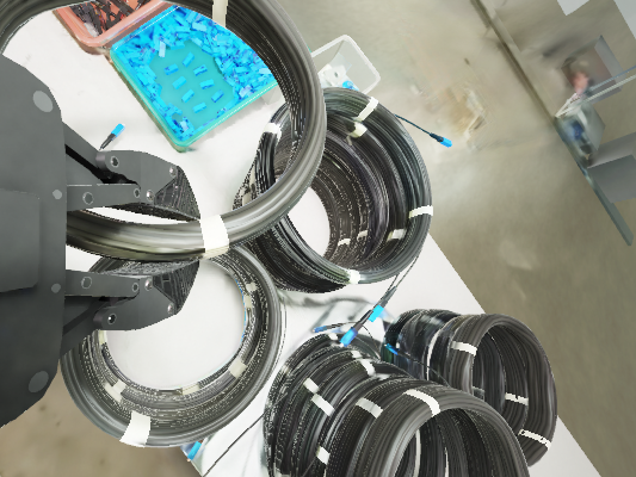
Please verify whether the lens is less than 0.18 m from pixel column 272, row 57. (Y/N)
N.
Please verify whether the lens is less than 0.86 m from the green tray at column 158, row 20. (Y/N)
Y.
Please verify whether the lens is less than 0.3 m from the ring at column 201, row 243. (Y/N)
Y.
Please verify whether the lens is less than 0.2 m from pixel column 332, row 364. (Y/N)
N.
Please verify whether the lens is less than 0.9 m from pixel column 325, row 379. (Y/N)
Y.
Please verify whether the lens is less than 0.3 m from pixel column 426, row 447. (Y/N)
N.
